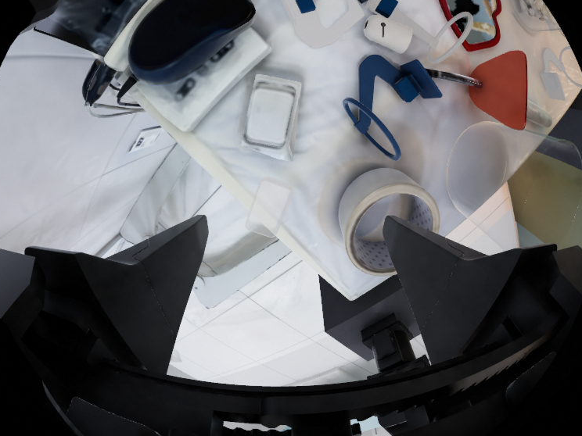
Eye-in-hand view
Depth to the blue ring holder at <422, 80>, please. Give it in centimetres. Tell me briefly. -> Maybe 15.8cm.
Depth to the curing light at <495, 97>, please. Give it in centimetres. Tell me briefly. -> Maybe 13.3cm.
Depth to the point at <118, 33>, please. Give it in centimetres. Tell me briefly. -> Maybe 12.4cm.
